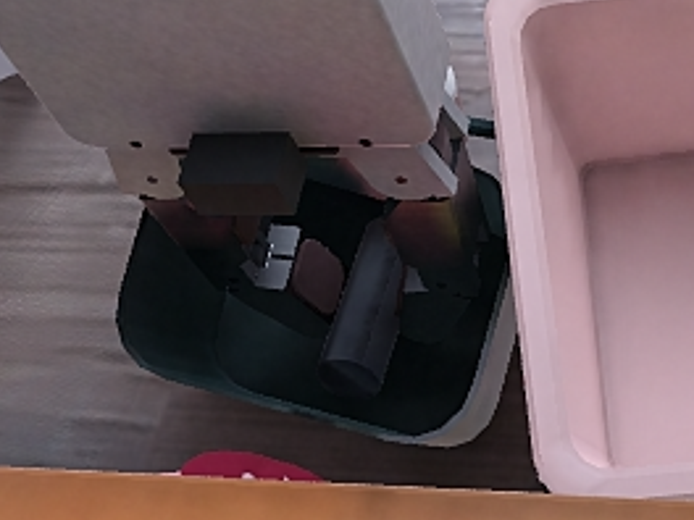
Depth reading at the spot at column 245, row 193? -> Its depth is about 0.573 m.
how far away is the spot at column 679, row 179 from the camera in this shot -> That's 0.775 m.
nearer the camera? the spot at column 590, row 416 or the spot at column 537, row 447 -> The spot at column 537, row 447, it seems.
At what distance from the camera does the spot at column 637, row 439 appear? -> The depth is 0.750 m.
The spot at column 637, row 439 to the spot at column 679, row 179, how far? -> roughly 0.133 m
